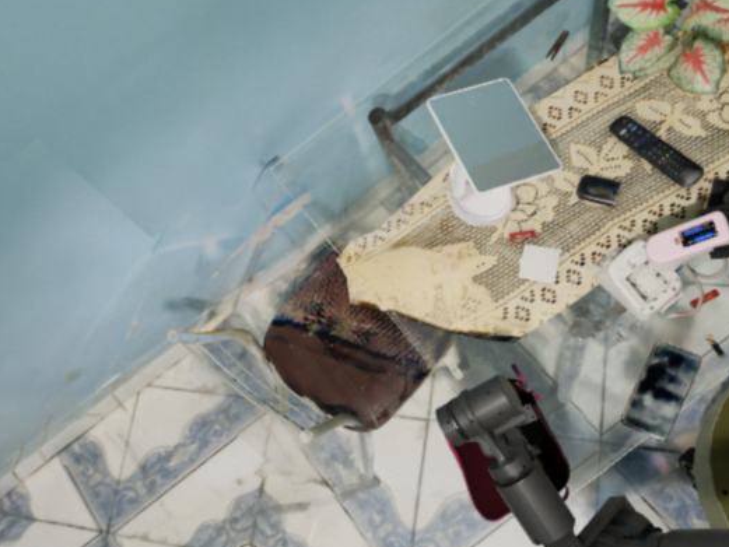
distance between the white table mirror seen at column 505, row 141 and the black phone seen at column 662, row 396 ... 0.52 meters
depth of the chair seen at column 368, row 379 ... 1.77 meters
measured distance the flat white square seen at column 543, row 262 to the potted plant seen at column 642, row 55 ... 0.41 meters
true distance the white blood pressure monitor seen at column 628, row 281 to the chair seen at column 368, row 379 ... 0.64 meters
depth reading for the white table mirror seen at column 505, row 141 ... 1.37 meters
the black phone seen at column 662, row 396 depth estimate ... 1.35 meters
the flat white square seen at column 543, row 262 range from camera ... 1.48 meters
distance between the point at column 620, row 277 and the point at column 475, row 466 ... 0.42 meters
